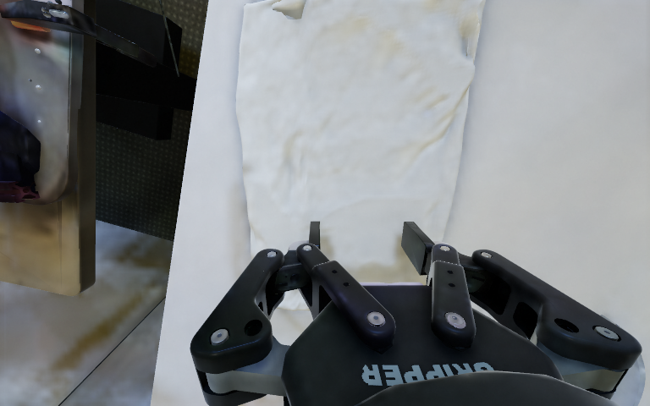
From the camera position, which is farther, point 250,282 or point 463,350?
point 250,282

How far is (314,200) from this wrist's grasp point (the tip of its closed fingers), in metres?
0.05

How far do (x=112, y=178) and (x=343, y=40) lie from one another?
4.941 ft

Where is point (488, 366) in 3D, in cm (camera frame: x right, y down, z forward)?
(4.7, 4.7, 6.2)

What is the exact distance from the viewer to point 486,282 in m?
0.11

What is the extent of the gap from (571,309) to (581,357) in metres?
0.02

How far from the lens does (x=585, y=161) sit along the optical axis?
20.9cm

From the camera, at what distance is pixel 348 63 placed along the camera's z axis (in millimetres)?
170

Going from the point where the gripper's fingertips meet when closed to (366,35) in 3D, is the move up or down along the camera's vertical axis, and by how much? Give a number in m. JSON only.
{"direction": "up", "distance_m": 0.147}

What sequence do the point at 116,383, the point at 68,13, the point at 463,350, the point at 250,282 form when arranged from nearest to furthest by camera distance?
1. the point at 463,350
2. the point at 250,282
3. the point at 68,13
4. the point at 116,383

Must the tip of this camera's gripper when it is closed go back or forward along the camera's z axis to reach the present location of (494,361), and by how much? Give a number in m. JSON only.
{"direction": "back", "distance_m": 0.107}

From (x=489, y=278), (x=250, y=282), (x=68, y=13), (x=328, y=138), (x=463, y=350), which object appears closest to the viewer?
(x=463, y=350)

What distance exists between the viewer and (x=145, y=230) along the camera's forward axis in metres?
1.24

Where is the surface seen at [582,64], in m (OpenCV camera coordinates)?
(0.218, -0.117, 0.184)

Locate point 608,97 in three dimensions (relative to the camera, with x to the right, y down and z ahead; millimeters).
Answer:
(250, -93, 192)

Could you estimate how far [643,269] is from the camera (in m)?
0.25

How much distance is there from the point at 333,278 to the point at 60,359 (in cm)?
104.2

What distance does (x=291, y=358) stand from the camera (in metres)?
0.07

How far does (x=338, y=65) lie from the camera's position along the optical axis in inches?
6.72

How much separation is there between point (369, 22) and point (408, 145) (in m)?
0.10

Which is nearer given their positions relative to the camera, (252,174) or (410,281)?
(252,174)

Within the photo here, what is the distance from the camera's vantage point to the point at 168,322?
26.8 cm

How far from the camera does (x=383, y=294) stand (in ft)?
0.29

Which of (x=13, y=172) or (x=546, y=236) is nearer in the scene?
(x=546, y=236)

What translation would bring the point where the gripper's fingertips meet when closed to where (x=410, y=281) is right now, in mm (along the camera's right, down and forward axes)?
(62, 60, 56)

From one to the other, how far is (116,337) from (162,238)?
615 mm

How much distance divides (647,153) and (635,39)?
105 mm
